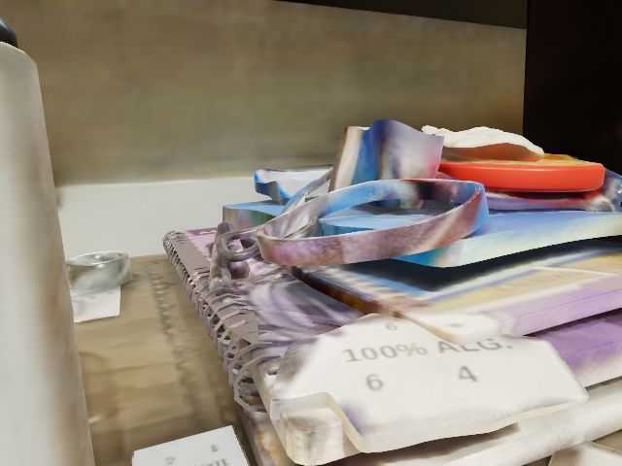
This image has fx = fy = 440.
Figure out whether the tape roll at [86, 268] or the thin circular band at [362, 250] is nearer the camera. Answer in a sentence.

Of the thin circular band at [362, 250] and the tape roll at [86, 268], nearest the camera position is the thin circular band.

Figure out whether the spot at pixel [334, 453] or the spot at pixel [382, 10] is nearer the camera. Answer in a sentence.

Of the spot at pixel [382, 10] and the spot at pixel [334, 453], nearest the camera position is the spot at pixel [334, 453].

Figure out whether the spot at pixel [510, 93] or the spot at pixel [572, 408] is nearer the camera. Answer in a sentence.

Of the spot at pixel [572, 408] and the spot at pixel [510, 93], nearest the camera position is the spot at pixel [572, 408].

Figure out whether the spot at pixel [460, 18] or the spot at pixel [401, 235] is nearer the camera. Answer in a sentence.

Of the spot at pixel [401, 235] and the spot at pixel [460, 18], nearest the camera position is the spot at pixel [401, 235].

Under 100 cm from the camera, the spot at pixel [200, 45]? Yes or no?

yes

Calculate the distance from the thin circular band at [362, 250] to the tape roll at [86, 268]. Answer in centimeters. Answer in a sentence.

The segment joining the thin circular band at [362, 250] and the tape roll at [86, 268] has a length of 19.9 cm.

